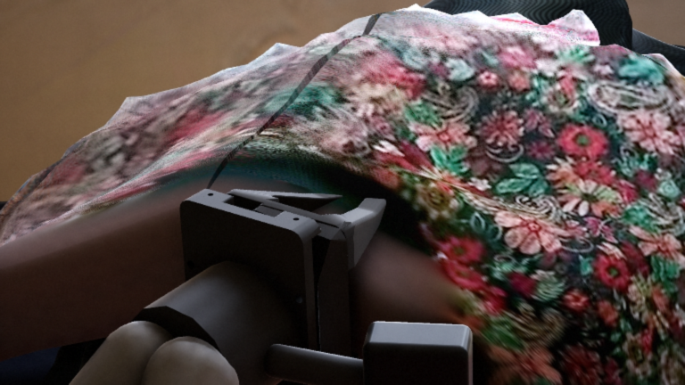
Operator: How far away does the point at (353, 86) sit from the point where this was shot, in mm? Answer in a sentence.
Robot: Looking through the camera, the point at (353, 86) is about 976mm away.
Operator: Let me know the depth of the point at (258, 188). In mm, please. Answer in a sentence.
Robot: The point at (258, 188) sits 891mm from the camera.
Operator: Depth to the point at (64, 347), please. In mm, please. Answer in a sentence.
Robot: In camera coordinates, the point at (64, 347) has a depth of 1093mm.
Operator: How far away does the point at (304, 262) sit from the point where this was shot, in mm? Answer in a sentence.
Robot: The point at (304, 262) lies at roughly 803mm from the camera.
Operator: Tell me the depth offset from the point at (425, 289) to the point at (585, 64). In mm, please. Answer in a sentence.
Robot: Along the viewing axis, the point at (585, 64) lies beyond the point at (425, 289) by 173mm.
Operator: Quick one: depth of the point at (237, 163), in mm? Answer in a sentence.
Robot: Looking through the camera, the point at (237, 163) is about 909mm away.
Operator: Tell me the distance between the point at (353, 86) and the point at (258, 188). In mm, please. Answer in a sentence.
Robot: The real-world distance between the point at (353, 86) and the point at (258, 188) is approximately 108mm.
